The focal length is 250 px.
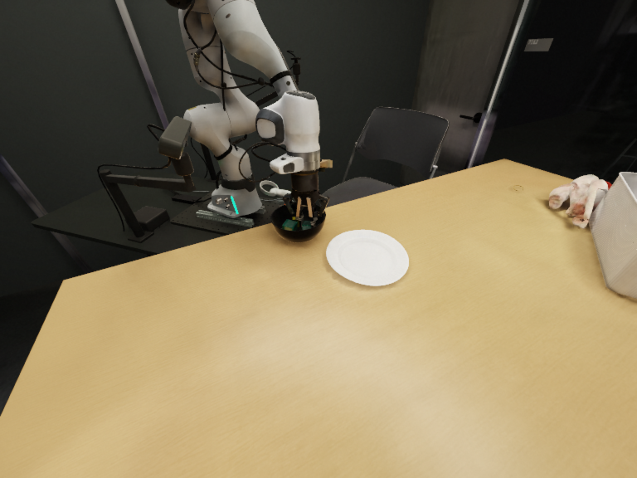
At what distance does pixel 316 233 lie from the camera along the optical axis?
0.75m

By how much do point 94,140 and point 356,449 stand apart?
2345mm

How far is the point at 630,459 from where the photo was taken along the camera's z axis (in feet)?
1.16

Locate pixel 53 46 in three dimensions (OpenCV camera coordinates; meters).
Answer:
(-1.533, -1.111, 1.453)

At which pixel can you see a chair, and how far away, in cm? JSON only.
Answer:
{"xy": [384, 134], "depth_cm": 148.5}

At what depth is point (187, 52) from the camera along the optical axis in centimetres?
72.8

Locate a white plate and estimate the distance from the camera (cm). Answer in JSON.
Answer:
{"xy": [352, 256], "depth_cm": 71.3}

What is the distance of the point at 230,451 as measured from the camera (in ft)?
1.23

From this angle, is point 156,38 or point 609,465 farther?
point 156,38

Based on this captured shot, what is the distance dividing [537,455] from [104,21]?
251.3 cm

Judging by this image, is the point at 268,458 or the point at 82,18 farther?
the point at 82,18

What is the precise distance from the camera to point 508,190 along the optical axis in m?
1.01

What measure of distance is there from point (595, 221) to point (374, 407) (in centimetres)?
89.2

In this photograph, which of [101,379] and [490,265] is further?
[490,265]

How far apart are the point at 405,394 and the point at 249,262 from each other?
1.597 feet

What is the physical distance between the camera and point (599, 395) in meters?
0.42

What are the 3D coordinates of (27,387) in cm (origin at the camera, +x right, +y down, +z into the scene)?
(-53.0, 27.0, 45.8)

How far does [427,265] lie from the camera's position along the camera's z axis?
67.9cm

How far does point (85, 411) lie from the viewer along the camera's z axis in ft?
1.39
